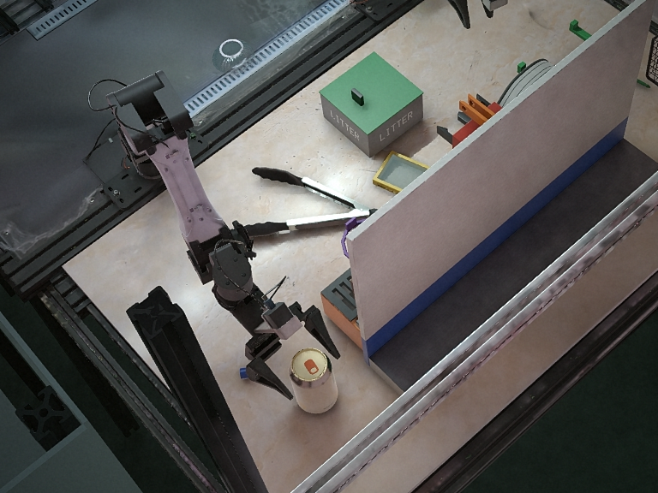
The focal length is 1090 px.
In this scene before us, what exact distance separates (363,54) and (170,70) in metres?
0.371

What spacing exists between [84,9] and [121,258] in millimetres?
597

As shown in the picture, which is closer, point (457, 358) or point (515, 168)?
point (457, 358)

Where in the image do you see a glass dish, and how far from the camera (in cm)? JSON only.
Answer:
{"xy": [234, 56], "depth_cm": 206.5}

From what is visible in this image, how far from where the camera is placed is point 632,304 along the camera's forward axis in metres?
1.777

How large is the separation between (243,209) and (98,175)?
28.0 centimetres

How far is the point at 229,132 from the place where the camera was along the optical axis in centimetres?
202.0

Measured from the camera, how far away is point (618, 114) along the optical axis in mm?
1793

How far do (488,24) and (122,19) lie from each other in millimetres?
723

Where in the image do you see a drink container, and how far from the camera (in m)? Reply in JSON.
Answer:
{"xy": [316, 372], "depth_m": 1.623}

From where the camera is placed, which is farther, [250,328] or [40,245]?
[40,245]

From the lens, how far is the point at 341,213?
6.235 feet

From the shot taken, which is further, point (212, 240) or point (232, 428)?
point (212, 240)

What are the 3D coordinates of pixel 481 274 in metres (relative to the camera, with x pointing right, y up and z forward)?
(0.248, -0.045, 1.776)

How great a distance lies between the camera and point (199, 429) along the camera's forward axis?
88.7 centimetres

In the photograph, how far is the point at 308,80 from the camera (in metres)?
2.055

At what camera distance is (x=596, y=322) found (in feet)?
5.746

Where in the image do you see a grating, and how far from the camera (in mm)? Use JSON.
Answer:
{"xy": [341, 282], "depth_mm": 1744}

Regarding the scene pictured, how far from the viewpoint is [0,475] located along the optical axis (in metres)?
1.711

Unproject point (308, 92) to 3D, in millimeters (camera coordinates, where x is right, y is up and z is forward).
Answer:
(-39, 289, 2044)

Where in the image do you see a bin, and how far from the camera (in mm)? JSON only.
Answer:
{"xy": [376, 98], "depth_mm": 1926}
